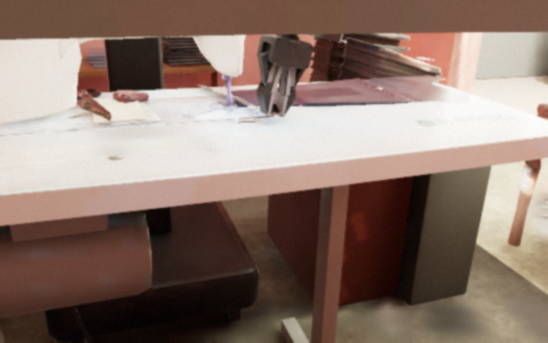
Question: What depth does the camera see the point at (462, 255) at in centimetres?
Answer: 161.0 centimetres

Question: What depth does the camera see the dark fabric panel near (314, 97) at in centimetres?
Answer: 105.9 centimetres

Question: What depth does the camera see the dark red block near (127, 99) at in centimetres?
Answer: 96.8 centimetres

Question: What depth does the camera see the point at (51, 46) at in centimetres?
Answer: 82.3 centimetres

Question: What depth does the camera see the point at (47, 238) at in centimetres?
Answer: 71.4 centimetres

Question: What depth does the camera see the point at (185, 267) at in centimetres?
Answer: 140.7 centimetres

